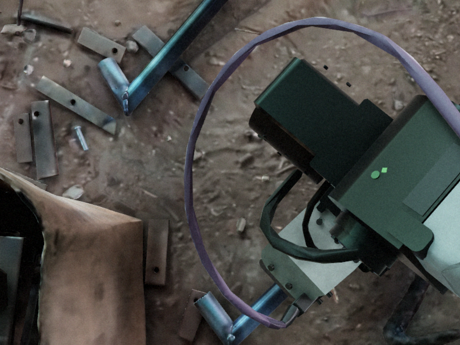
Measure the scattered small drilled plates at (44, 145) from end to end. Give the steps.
Actual size ≈ 7.9 cm
Endpoints: (40, 100), (48, 177)
Size in the image = √((48 − 40)² + (177 − 100)²) = 77 px
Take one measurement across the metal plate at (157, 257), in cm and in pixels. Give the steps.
Actual size ≈ 6.4 cm
Endpoints: (155, 285), (159, 219)
Size in the image = √((159 − 155)² + (285 − 219)²) = 66 px
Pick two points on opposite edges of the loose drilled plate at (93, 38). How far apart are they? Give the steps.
Actual size ≈ 5.1 cm
Endpoints: (80, 34), (123, 56)
Size in the image = √((123 − 80)² + (56 − 34)²) = 48 px
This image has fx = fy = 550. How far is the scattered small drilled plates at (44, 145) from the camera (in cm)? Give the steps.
Depth = focal length × actual size ÷ size in the image = 550 × 7.9 ÷ 77 = 56.4 cm
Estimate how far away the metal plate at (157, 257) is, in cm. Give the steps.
Depth = focal length × actual size ÷ size in the image = 550 × 6.4 ÷ 66 = 53.3 cm
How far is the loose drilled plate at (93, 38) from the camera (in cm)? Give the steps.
Depth = focal length × actual size ÷ size in the image = 550 × 5.1 ÷ 48 = 58.4 cm
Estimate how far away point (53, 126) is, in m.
0.558
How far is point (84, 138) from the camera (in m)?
0.556
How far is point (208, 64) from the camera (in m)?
0.551
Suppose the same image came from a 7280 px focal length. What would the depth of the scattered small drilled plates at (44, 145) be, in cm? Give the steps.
Depth = focal length × actual size ÷ size in the image = 7280 × 7.9 ÷ 77 = 746.9 cm
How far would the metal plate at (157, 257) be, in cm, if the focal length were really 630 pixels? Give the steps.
Depth = focal length × actual size ÷ size in the image = 630 × 6.4 ÷ 66 = 61.1 cm
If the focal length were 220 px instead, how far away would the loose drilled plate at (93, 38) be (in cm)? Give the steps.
Depth = focal length × actual size ÷ size in the image = 220 × 5.1 ÷ 48 = 23.4 cm
